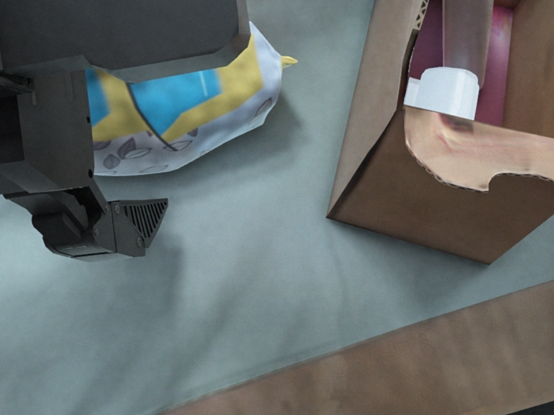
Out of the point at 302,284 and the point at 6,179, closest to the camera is the point at 6,179.
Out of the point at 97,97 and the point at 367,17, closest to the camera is the point at 97,97.
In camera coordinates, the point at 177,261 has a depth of 430 millimeters.
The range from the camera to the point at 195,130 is 416 millimeters.
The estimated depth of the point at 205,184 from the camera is 453 millimeters.
